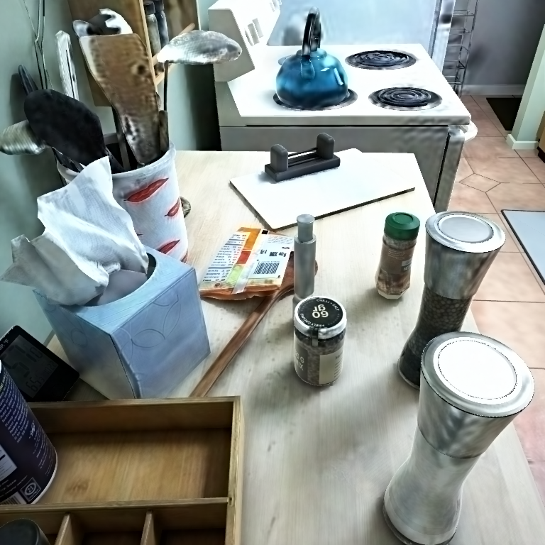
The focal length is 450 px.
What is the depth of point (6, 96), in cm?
48.1
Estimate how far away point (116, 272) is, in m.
0.442
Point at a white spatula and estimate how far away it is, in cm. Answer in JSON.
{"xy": [61, 37], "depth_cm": 49.0}
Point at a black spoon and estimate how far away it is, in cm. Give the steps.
Position in the image: (64, 128)
Edges: (28, 94), (122, 166)
Span in pixels = √((122 - 28)² + (166 - 94)²) = 118 px
Real span ≈ 12.8 cm
Distance = focal length · real span / span in pixels = 450 · 12.8 / 118 = 48.8 cm
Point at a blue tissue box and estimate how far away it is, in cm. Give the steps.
Position in the image: (163, 338)
Edges: (66, 356), (200, 302)
Span in pixels = √((200 - 66)² + (356 - 302)²) = 144 px
Real span ≈ 15.7 cm
Distance = focal length · real span / span in pixels = 450 · 15.7 / 144 = 49.1 cm
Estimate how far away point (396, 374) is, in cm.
50.5
